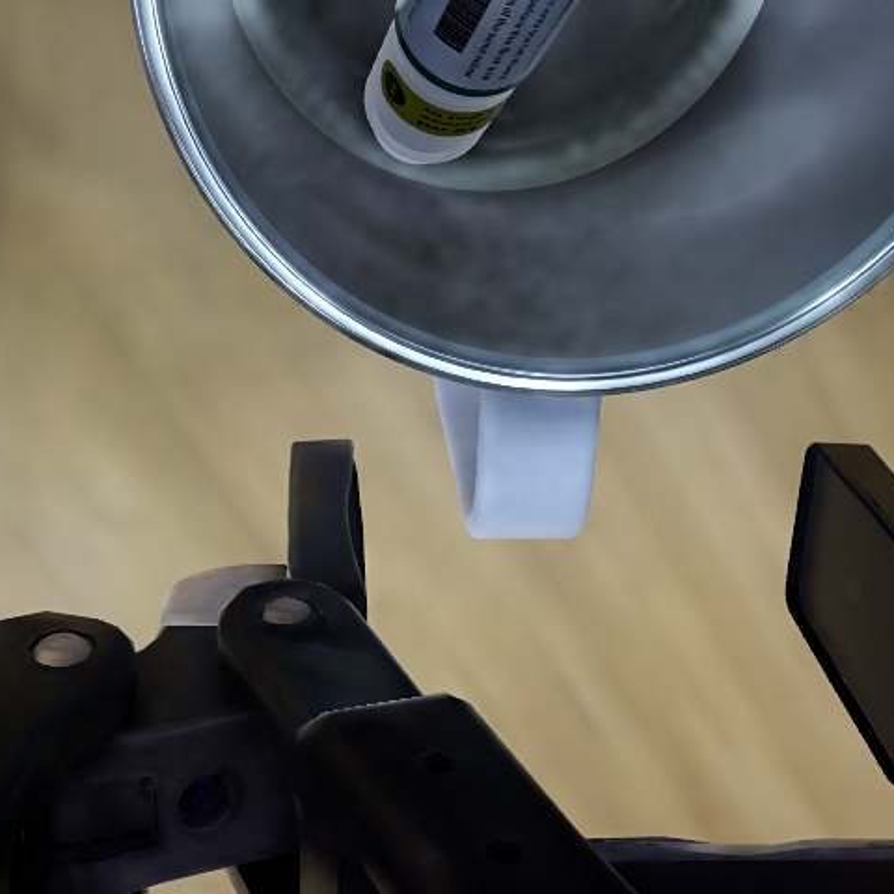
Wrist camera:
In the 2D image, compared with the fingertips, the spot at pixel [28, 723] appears lower.
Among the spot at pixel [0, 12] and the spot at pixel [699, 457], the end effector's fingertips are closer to the spot at pixel [699, 457].
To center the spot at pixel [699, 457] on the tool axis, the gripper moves 3.9 cm right and 3.2 cm down.
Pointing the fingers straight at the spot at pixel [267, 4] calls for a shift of 3.7 cm left and 4.8 cm up.
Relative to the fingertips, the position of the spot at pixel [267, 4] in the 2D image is higher.
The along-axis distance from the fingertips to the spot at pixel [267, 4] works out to 7.3 cm.
